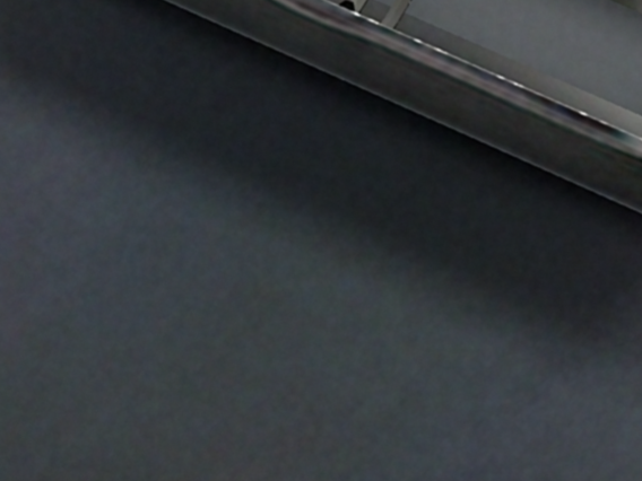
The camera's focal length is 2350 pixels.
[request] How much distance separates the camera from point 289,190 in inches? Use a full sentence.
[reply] In camera coordinates, point 289,190 has a depth of 12.7 inches.
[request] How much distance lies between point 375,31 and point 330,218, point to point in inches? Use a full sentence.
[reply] The estimated distance from point 330,218 to point 375,31 is 1.3 inches.
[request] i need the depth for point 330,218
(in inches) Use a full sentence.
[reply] Measured from the camera, point 330,218 is 12.6 inches away.
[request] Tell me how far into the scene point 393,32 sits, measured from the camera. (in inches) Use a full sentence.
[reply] From the lens, point 393,32 is about 11.8 inches away.
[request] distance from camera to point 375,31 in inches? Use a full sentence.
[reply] The distance from the camera to point 375,31 is 11.8 inches.
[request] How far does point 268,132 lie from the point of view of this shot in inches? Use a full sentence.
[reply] Point 268,132 is at a depth of 12.8 inches.
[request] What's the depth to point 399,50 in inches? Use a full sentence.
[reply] Point 399,50 lies at roughly 11.8 inches from the camera.
